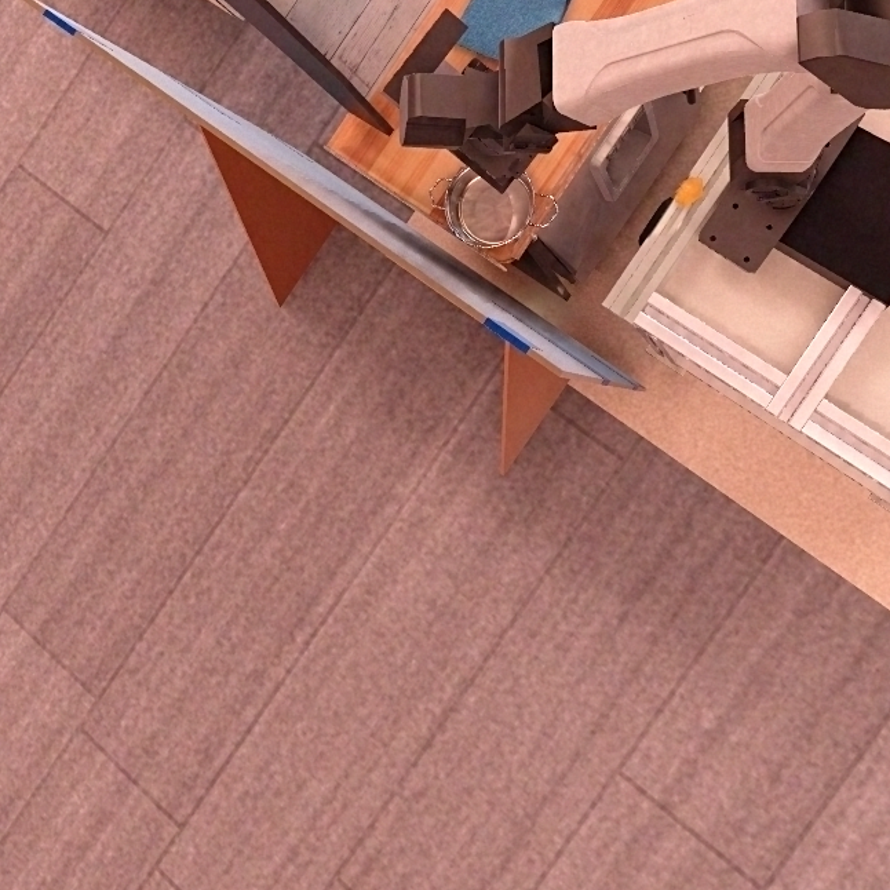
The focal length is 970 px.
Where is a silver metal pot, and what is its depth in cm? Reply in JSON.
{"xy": [475, 226], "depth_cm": 106.2}
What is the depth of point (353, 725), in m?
1.553
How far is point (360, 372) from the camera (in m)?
1.626
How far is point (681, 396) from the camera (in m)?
1.491
